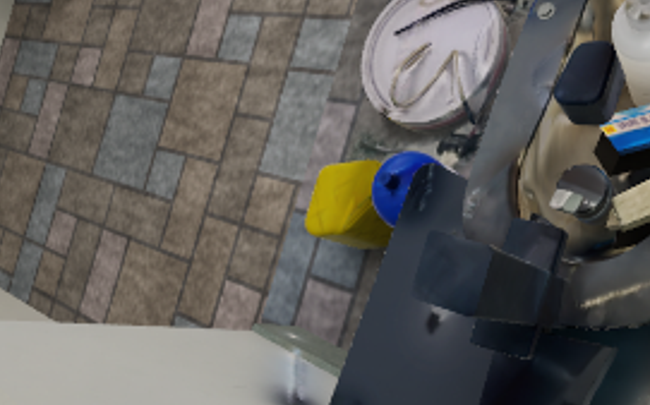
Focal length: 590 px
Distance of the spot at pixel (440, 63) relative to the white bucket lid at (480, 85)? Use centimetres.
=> 9.4
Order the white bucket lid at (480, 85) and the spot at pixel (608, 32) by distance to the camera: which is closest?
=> spot at pixel (608, 32)
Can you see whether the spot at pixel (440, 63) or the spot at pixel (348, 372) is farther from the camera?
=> spot at pixel (440, 63)
